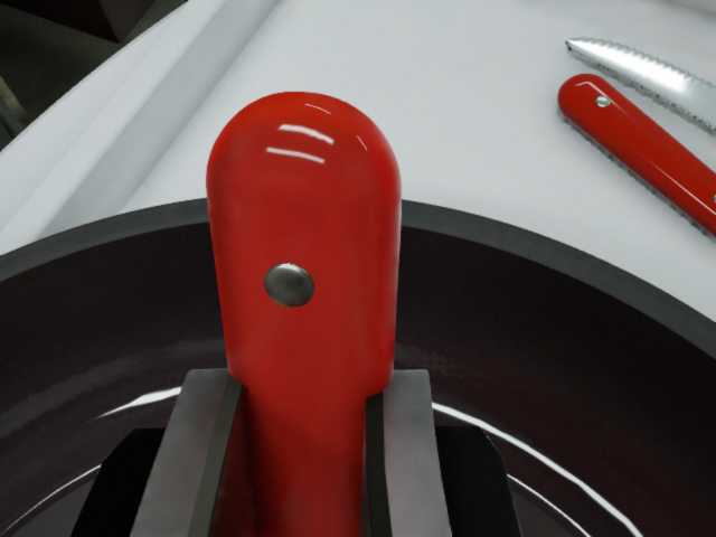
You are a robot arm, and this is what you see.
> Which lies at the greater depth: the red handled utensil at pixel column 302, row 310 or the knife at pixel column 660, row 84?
The knife
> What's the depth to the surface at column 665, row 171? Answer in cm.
26.5 cm
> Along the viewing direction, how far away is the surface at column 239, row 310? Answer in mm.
83 mm
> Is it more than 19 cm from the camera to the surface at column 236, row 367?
No
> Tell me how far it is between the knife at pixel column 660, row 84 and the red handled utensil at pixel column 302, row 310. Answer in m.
0.244 m
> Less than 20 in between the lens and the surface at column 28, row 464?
Yes
